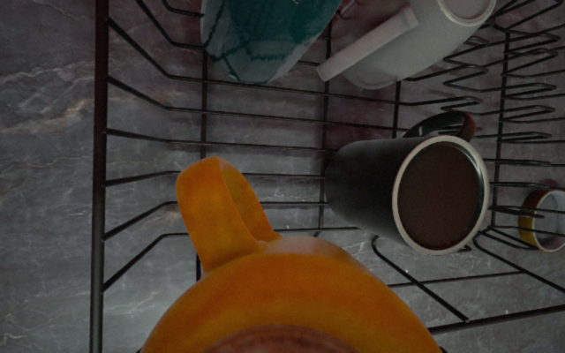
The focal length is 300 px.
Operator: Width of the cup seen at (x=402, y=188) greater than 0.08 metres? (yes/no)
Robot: yes
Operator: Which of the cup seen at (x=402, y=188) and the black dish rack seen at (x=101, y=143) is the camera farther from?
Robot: cup
